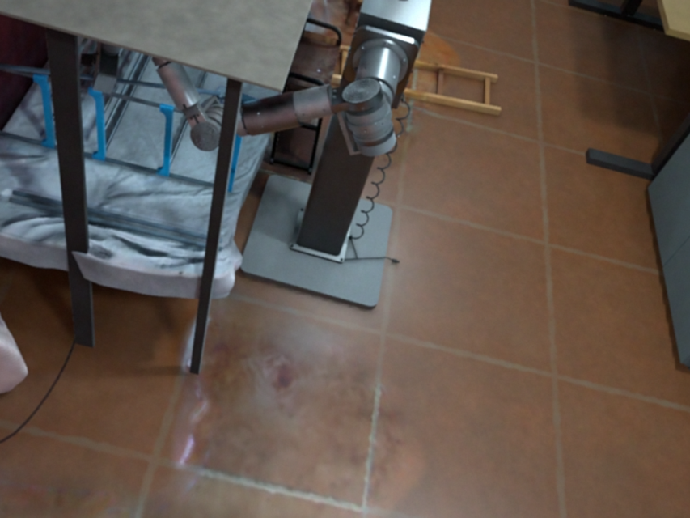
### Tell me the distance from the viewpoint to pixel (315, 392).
2.35 meters

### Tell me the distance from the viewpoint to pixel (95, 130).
2.21 meters

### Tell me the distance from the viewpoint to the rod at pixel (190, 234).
2.03 meters

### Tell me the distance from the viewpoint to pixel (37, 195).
2.01 meters

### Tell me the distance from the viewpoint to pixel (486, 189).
3.12 meters

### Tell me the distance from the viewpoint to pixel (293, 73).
2.60 meters

